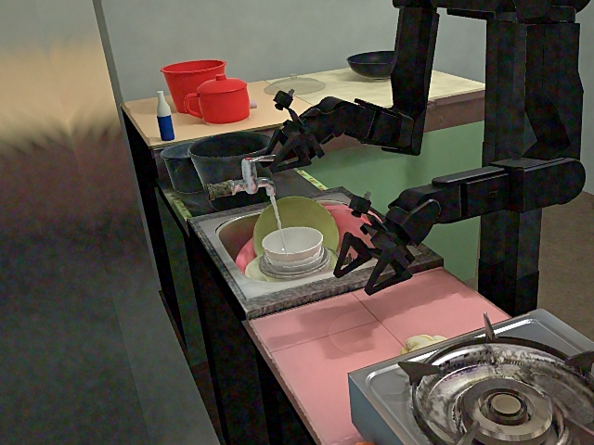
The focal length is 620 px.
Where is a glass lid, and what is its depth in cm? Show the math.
Position in the image: (301, 84)
Opposite edges: (271, 84), (324, 84)
Size in the image = 324 − 271 = 53 px
Actual size ≈ 21.6 cm
Distance = focal length × actual size ÷ size in the image = 620 × 21.6 ÷ 53 = 252.7 cm
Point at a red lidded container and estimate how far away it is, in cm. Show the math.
Position in the image: (225, 97)
Opposite edges: (194, 116), (246, 88)
Size in the image = √((246 − 194)² + (116 − 88)²) = 59 px
Actual size ≈ 20.0 cm
Distance = focal length × actual size ÷ size in the image = 620 × 20.0 ÷ 59 = 210.2 cm
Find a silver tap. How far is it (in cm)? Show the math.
Position in the image: (255, 183)
Opposite edges: (204, 188), (273, 183)
Size in the image = √((273 − 204)² + (188 − 183)²) = 69 px
Actual size ≈ 13.7 cm
Distance = focal length × actual size ÷ size in the image = 620 × 13.7 ÷ 69 = 123.1 cm
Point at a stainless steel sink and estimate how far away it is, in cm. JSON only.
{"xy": [219, 235], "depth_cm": 147.1}
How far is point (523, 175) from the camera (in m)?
1.115
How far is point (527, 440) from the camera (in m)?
0.708
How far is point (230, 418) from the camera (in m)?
1.821
